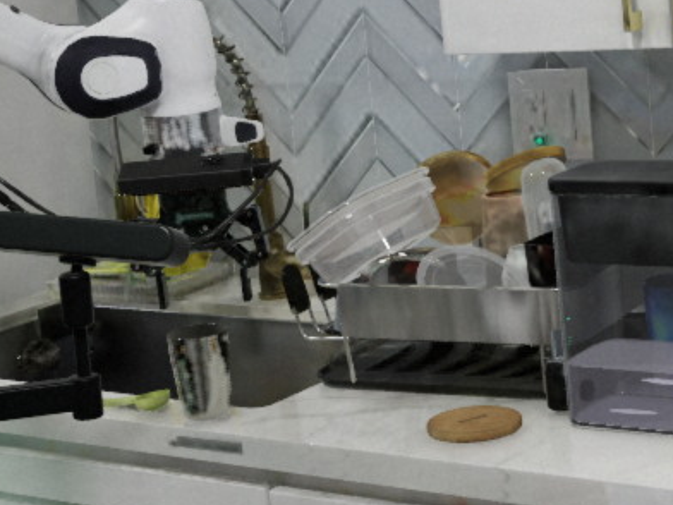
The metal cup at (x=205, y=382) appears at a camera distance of 2.0 m.
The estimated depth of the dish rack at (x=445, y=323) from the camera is 2.0 m.
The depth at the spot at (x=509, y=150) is 2.4 m.
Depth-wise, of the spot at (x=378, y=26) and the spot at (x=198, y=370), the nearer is the spot at (x=198, y=370).
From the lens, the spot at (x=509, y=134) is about 2.4 m away.
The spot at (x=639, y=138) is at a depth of 2.3 m.
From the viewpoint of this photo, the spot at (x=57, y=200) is 2.9 m away.
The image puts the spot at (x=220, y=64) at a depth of 2.7 m.
